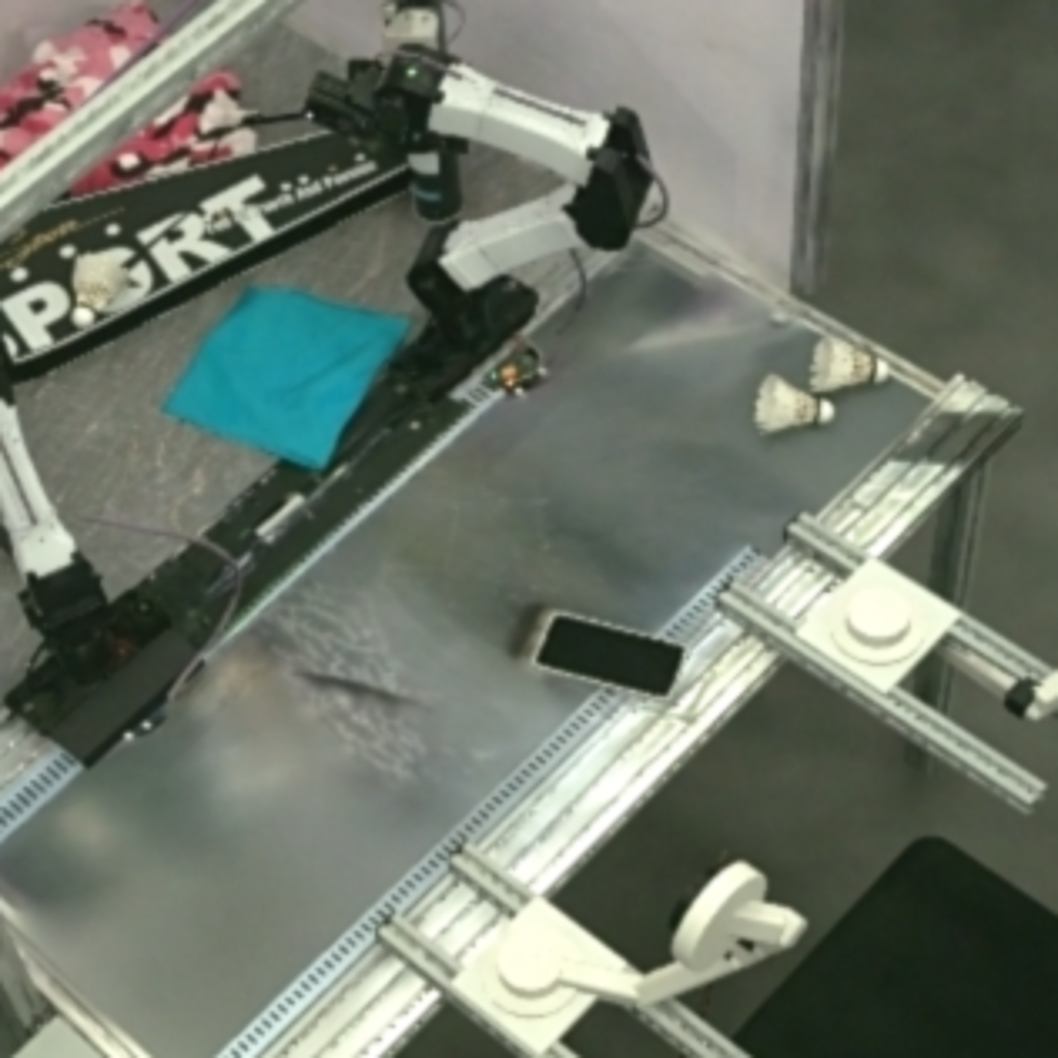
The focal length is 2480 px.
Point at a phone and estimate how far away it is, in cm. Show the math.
Pixel: (570, 641)
Edges: (542, 639), (681, 676)
Size in the image = sqrt((681 - 542)^2 + (676 - 639)^2) = 144 px
Physical size: about 15.6 cm
Distance = focal length * physical size / size in the image = 2480 * 15.6 / 144 = 268.7 cm
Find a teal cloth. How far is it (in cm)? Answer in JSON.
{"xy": [296, 363], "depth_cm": 295.2}
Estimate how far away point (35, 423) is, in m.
2.961
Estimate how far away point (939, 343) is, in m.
3.830
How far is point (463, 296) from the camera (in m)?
2.819
